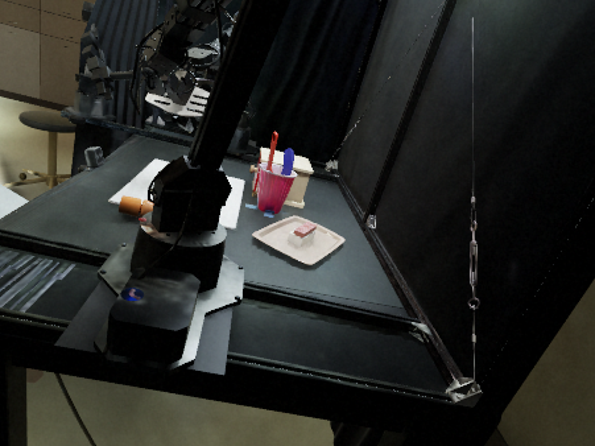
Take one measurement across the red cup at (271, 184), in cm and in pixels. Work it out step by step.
Real size ≈ 13.4 cm
Edges: (261, 211), (279, 166)
Size in pixels = √((279 - 261)² + (211 - 166)²) = 48 px
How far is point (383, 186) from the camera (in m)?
1.009
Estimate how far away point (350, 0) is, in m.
1.369
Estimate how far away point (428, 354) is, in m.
0.616
